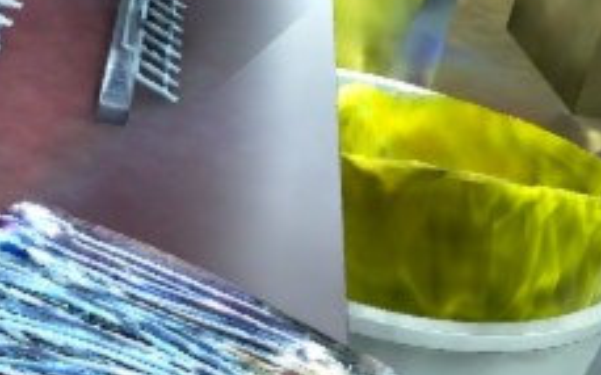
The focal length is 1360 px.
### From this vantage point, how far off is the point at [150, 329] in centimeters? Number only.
57

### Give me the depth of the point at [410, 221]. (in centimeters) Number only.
121

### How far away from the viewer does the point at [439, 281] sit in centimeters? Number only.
124

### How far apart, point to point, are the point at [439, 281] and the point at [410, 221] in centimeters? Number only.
7

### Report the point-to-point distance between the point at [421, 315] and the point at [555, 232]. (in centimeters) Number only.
16

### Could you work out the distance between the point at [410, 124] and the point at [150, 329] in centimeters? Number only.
101

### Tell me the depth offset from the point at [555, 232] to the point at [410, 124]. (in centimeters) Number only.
35

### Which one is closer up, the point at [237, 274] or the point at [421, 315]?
point at [237, 274]

